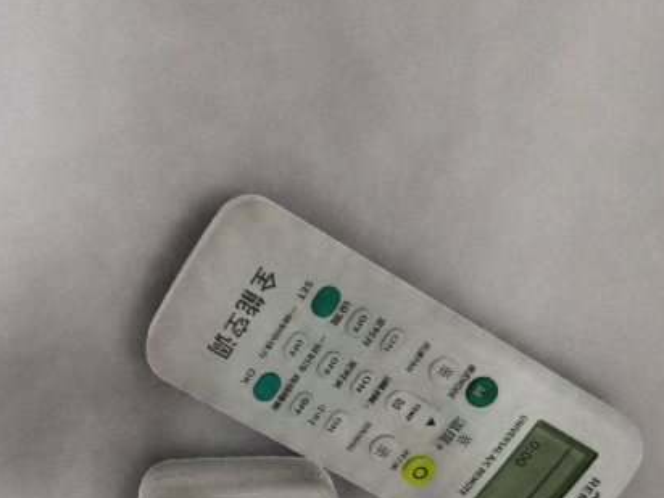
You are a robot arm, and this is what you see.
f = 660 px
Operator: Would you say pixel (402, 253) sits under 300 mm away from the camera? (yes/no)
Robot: Yes
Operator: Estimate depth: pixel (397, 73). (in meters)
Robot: Maybe 0.171 m.
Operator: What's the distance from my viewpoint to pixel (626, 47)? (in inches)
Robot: Depth: 7.1 in.
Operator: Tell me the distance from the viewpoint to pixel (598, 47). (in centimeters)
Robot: 18.0 cm or so.
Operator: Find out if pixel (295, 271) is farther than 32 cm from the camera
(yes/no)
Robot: No
